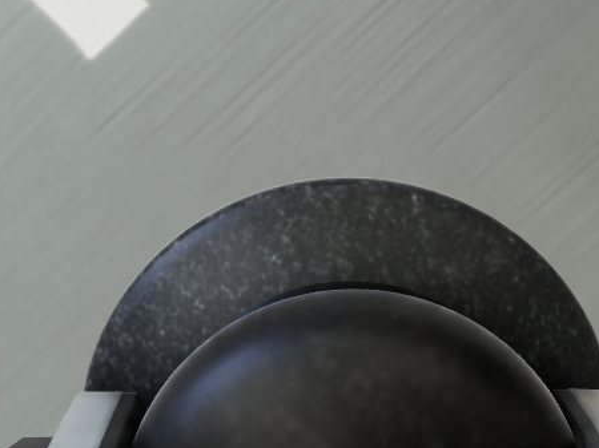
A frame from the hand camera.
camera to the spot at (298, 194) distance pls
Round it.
approximately 5 inches
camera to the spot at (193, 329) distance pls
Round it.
approximately 5 inches
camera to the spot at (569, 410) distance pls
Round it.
approximately 5 inches
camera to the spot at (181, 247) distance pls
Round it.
approximately 5 inches
